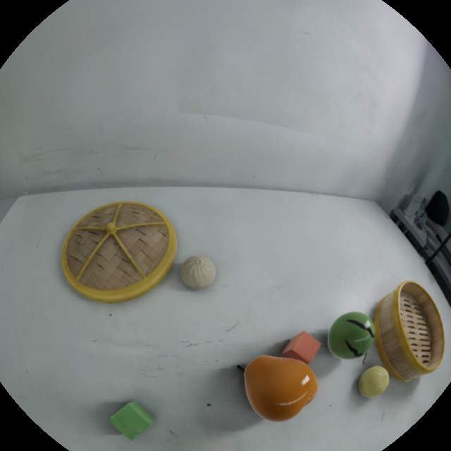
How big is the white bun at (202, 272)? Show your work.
True size ≈ 5.0 cm
Endpoints: (181, 272), (215, 272)
Size in pixels = 215 − 181 = 34 px
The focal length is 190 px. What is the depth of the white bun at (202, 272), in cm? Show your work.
Depth = focal length × true size / size in pixels = 190 × 5.0 / 34 = 27.9 cm
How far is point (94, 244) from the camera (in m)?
0.26
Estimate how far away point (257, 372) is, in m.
0.16
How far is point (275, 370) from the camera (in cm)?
15.0
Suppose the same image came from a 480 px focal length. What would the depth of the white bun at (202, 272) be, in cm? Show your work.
Depth = focal length × true size / size in pixels = 480 × 5.0 / 34 = 70.6 cm
